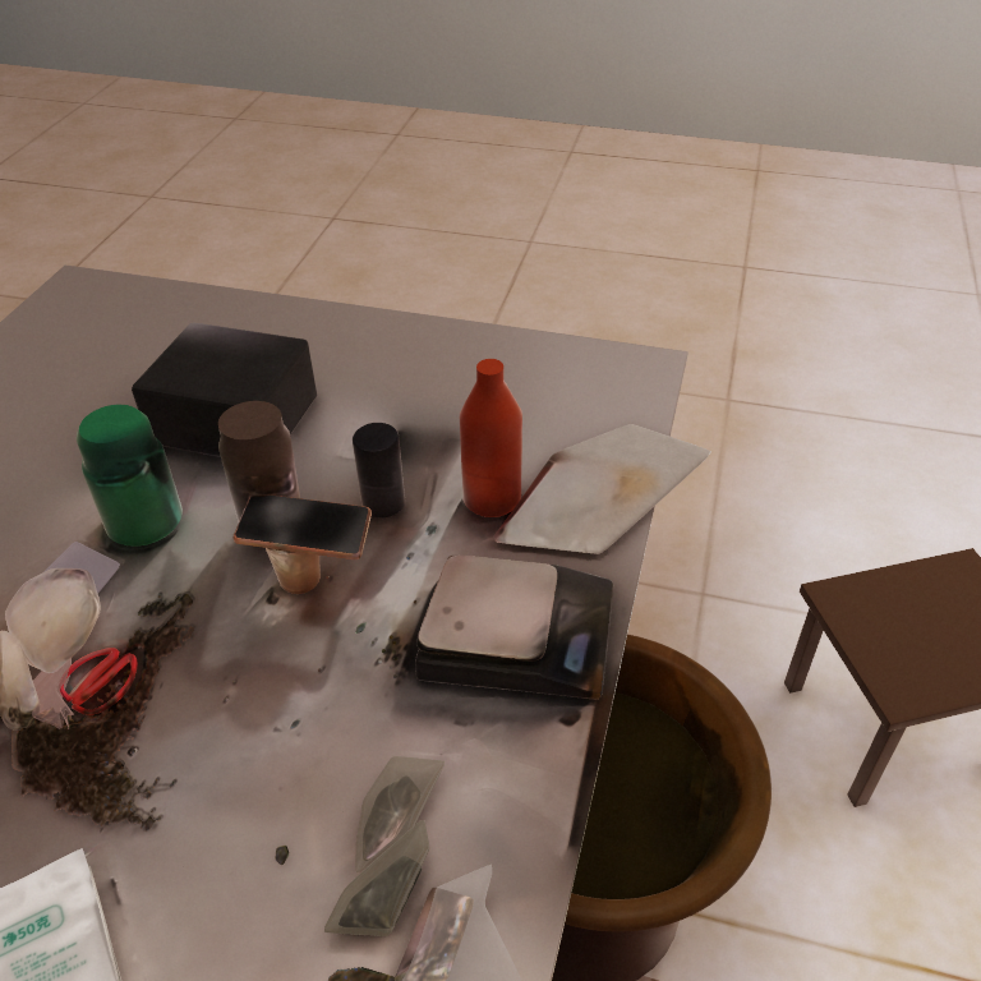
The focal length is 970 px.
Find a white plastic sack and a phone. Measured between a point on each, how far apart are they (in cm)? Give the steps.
White plastic sack: at (37, 609), depth ≈ 113.6 cm
Phone: at (266, 519), depth ≈ 120.5 cm
Difference across the image ≈ 27.3 cm
Depth difference = 120.5 - 113.6 = 6.9 cm
Straight-line distance = sqrt(difference across the image^2 + depth difference^2) = sqrt(27.3^2 + 6.9^2) = 28.2 cm
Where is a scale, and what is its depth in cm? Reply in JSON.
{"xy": [570, 627], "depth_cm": 116.1}
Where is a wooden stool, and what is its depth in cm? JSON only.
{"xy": [921, 602], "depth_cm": 146.0}
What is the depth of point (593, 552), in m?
1.272
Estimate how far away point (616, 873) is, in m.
1.115
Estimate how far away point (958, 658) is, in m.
1.385
